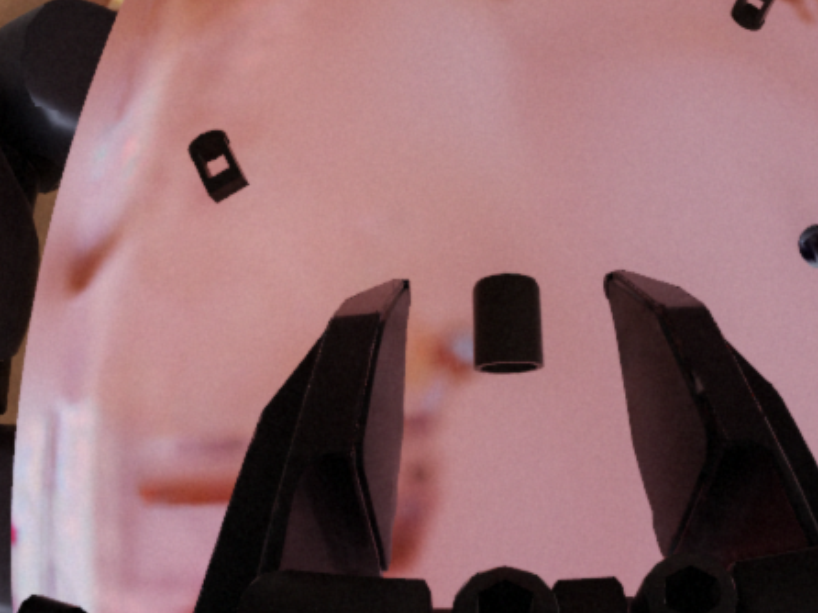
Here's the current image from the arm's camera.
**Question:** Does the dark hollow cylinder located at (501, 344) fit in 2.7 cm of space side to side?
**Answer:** yep

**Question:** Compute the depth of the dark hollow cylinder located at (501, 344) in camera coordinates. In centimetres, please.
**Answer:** about 11.5 cm

